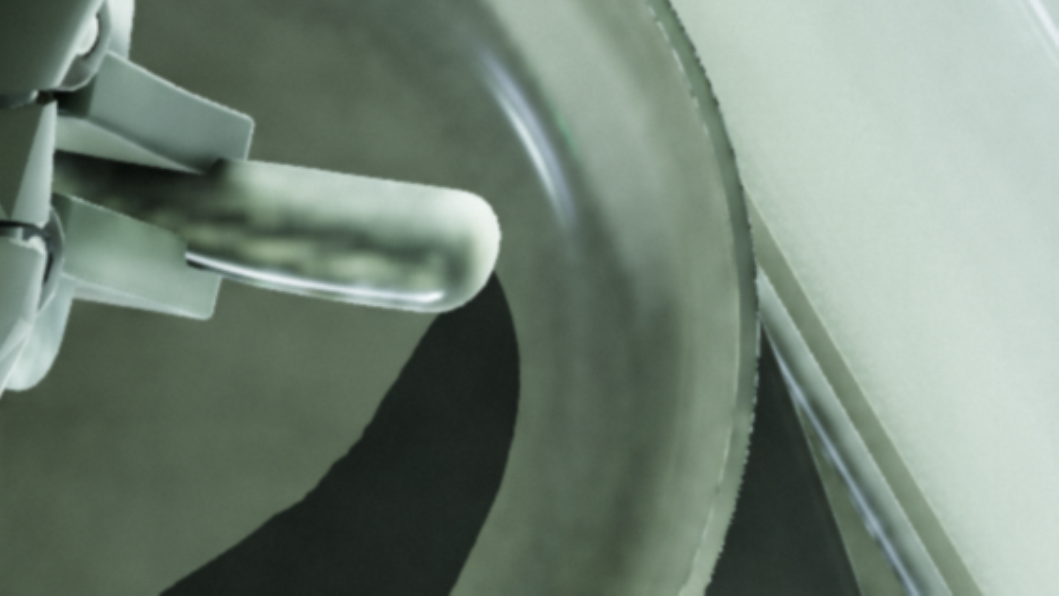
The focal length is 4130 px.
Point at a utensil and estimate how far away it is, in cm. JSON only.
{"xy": [371, 250], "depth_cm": 40.0}
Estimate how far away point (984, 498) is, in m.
0.65
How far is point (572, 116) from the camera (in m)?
0.58
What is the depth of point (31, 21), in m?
0.34
